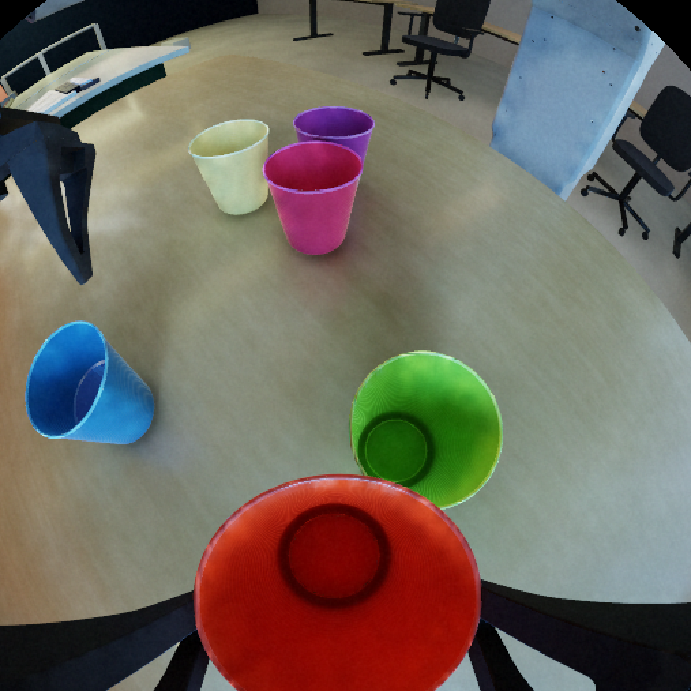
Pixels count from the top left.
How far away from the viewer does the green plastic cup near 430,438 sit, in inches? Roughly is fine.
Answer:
9in from the camera.
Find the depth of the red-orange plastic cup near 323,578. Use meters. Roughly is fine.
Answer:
Maybe 0.13m.
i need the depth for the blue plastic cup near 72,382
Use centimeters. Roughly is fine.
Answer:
The camera is 18cm from the blue plastic cup near 72,382.
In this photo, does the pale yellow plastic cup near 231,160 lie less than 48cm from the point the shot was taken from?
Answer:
yes
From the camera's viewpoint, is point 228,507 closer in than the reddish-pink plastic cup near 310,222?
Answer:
yes
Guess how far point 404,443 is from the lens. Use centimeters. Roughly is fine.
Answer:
It's 22cm away.
